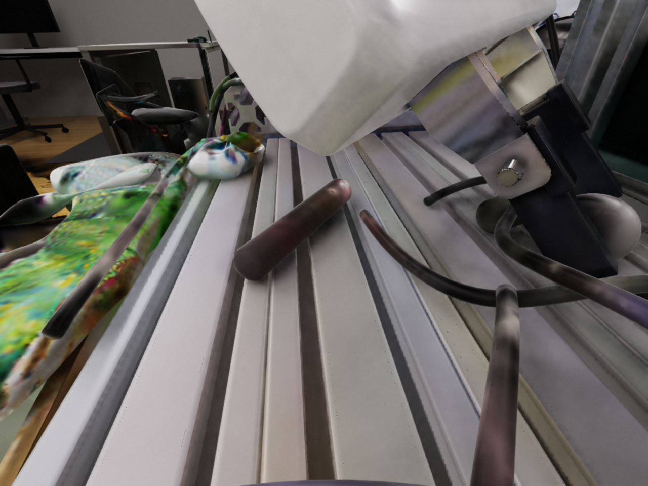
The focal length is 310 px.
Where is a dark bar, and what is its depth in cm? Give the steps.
Pixel: (279, 234)
Endpoints: (283, 216), (304, 240)
Span in the image = sqrt((304 - 283)^2 + (240 - 216)^2) = 32 px
Real span ≈ 1.5 cm
Distance from the camera = focal length * real span / span in the image = 310 * 1.5 / 32 = 14.5 cm
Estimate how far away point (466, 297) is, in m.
0.10
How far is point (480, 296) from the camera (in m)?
0.10
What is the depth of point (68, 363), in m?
0.29
